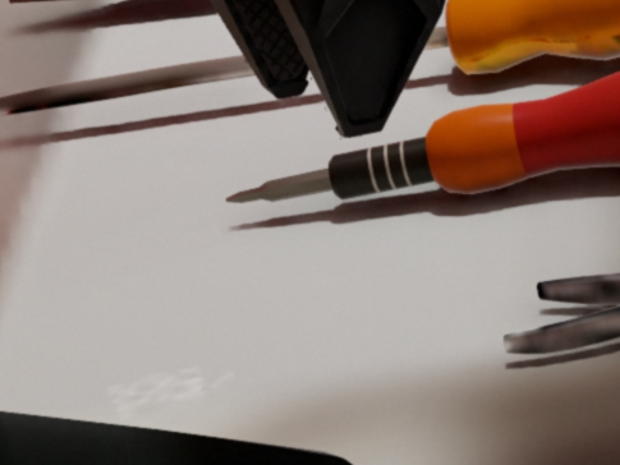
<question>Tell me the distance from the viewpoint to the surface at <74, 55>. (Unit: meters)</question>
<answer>0.781 m.</answer>
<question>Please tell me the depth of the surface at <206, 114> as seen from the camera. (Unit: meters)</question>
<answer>0.735 m.</answer>
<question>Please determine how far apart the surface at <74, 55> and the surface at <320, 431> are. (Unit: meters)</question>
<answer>0.203 m.</answer>
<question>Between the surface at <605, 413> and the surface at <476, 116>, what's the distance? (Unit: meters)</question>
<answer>0.097 m.</answer>
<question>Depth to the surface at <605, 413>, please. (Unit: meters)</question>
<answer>0.584 m.</answer>
